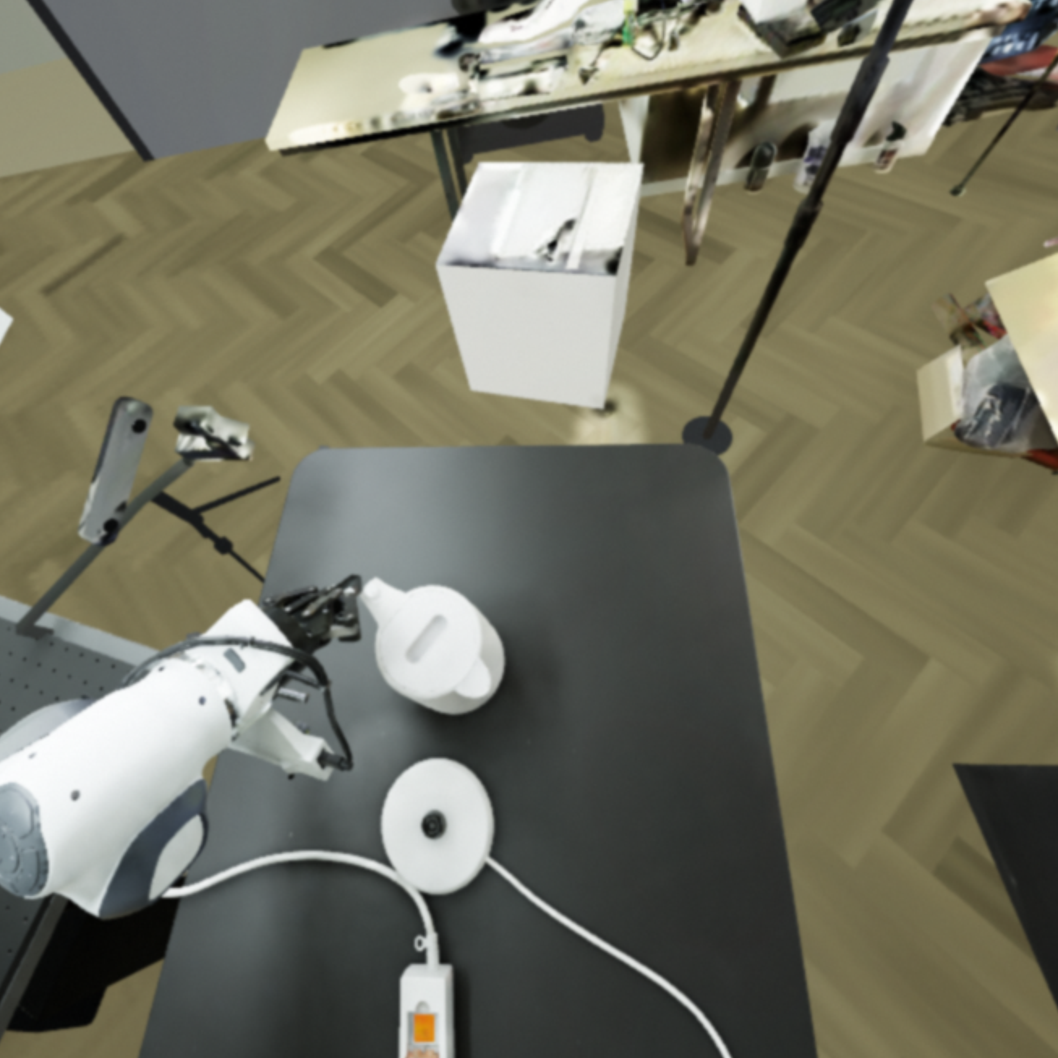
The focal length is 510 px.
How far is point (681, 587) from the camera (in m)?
0.69
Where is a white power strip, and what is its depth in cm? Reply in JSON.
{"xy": [422, 1013], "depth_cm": 52.1}
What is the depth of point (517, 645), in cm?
69.7
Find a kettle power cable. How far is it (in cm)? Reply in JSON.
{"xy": [535, 900], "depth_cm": 56.8}
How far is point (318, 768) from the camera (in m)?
0.45
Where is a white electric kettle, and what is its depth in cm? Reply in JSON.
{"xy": [457, 661], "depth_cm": 54.5}
